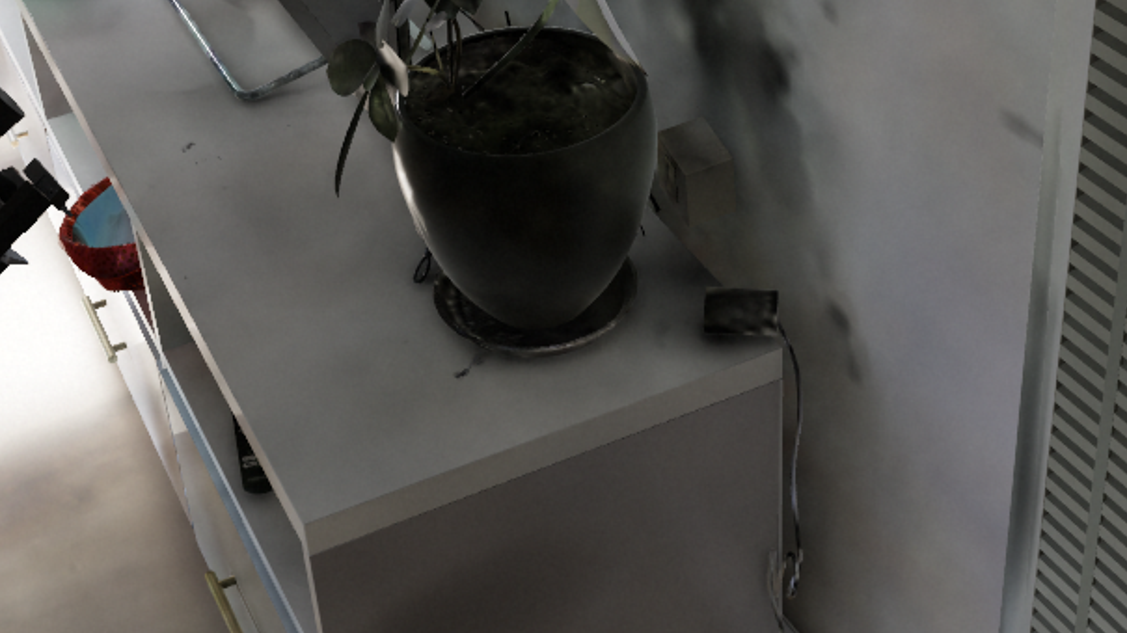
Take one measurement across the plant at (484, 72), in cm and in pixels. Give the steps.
Actual size ≈ 26.5 cm
Edges: (329, 84), (638, 61)
Size in pixels = √((638 - 329)² + (84 - 61)²) = 310 px
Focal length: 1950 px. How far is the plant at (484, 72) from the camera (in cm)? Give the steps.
Distance from the camera = focal length · actual size / size in pixels = 1950 · 26.5 / 310 = 166.7 cm
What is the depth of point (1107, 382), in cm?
115.1
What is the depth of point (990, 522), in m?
1.631
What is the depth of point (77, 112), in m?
2.193
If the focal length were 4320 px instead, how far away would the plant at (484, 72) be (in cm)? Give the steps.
Distance from the camera = focal length · actual size / size in pixels = 4320 · 26.5 / 310 = 369.3 cm
